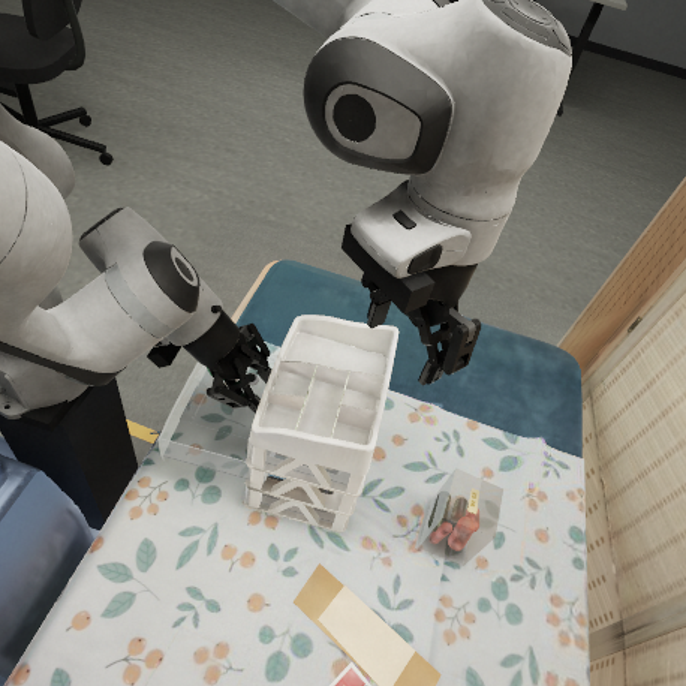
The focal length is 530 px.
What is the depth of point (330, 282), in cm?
117.4
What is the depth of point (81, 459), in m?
0.934
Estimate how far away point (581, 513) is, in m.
0.908
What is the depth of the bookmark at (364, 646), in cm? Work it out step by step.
Real size ≈ 6.4 cm
Edges: (352, 660), (386, 624)
Size in the image = √((386 − 352)² + (660 − 624)²) = 50 px
Distance = focal length × real size ÷ size in the image = 530 × 6.4 ÷ 50 = 67.8 cm
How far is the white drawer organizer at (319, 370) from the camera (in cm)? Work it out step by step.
Real size ≈ 29.6 cm
Edges: (248, 507), (301, 316)
Size in the image = √((301 − 248)² + (507 − 316)²) = 198 px
Distance = focal length × real size ÷ size in the image = 530 × 29.6 ÷ 198 = 79.2 cm
